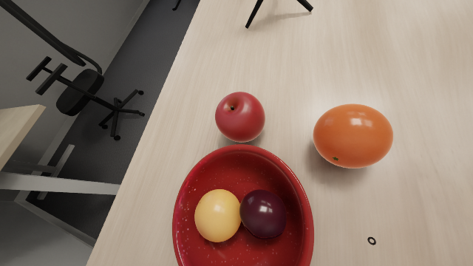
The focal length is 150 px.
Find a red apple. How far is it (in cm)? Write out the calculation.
Pixel: (241, 120)
Endpoints: (240, 91), (240, 142)
Size in pixels = 142 - 91 = 51 px
True size: about 7.3 cm
Distance from the camera = focal length * true size / size in pixels = 150 * 7.3 / 51 = 21.5 cm
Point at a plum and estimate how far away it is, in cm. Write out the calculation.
Pixel: (267, 224)
Endpoints: (239, 214), (286, 214)
Size in pixels = 286 - 239 = 47 px
True size: about 5.1 cm
Distance from the camera = focal length * true size / size in pixels = 150 * 5.1 / 47 = 16.3 cm
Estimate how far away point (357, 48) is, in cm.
25.4
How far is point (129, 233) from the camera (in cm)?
27.0
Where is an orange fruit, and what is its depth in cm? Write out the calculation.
Pixel: (354, 128)
Endpoints: (352, 103), (352, 168)
Size in pixels = 168 - 103 = 65 px
True size: about 6.8 cm
Distance from the camera = focal length * true size / size in pixels = 150 * 6.8 / 65 = 15.7 cm
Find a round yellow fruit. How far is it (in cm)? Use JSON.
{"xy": [221, 210], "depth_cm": 17.2}
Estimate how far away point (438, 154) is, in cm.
16.8
